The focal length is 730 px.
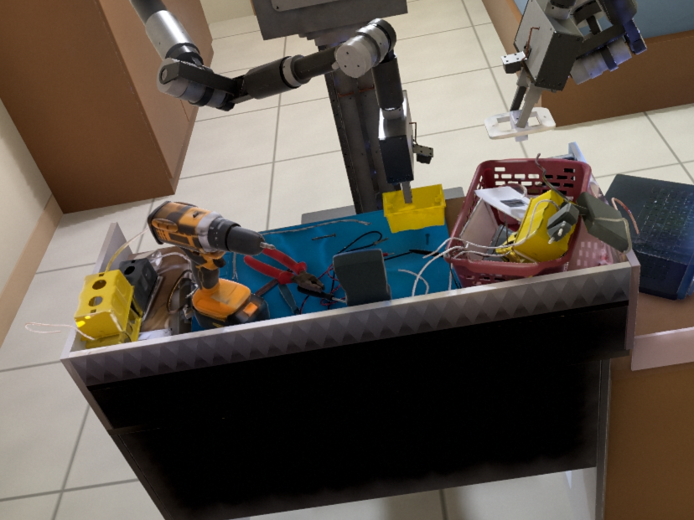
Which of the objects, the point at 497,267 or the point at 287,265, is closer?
the point at 497,267

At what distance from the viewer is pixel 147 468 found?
1.303 metres

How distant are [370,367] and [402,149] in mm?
345

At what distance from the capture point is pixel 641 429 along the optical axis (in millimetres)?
1293

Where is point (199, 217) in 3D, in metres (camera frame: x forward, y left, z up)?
(1.063, 0.211, 0.061)

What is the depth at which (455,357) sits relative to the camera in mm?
1147

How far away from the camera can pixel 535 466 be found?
1337 mm

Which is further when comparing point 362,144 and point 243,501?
point 362,144

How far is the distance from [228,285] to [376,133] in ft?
2.988

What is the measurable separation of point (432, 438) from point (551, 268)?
397mm

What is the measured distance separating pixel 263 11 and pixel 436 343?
2.507ft

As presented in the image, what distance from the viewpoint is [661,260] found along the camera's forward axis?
4.396 feet

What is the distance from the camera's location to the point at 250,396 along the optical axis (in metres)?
1.190

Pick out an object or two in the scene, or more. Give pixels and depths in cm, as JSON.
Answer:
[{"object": "yellow wall box", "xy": [427, 215], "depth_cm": 128.0}]

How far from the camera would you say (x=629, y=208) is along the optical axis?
147.3 centimetres

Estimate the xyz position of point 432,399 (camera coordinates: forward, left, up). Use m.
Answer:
(1.207, -0.141, -0.230)

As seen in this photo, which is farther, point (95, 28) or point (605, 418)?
point (95, 28)

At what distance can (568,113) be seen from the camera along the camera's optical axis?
3.018 m
